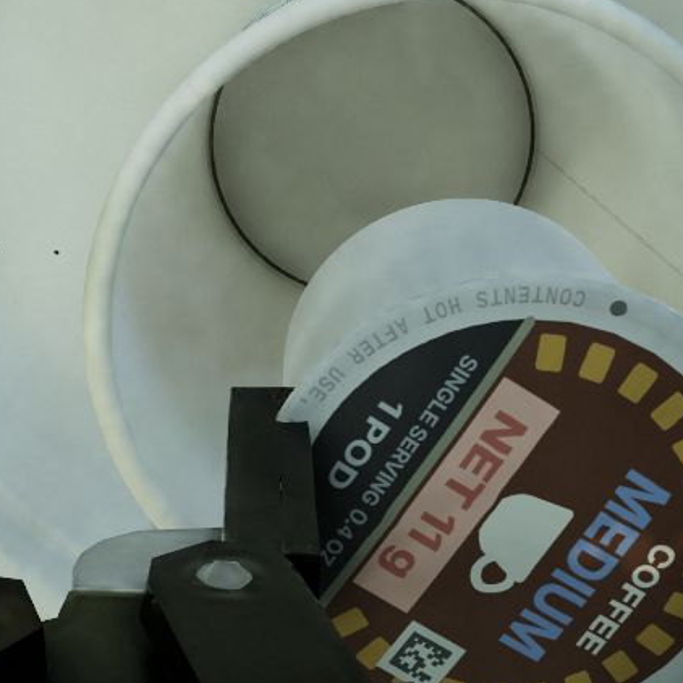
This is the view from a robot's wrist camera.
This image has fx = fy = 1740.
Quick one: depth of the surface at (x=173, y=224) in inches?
10.7 in
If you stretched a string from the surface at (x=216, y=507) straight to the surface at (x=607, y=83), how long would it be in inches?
3.3 in
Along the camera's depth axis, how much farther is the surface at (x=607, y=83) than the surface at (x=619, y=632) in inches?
3.5 in
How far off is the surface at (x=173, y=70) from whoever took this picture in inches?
12.5 in
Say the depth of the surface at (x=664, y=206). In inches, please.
10.0 in
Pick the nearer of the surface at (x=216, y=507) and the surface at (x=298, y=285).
the surface at (x=216, y=507)
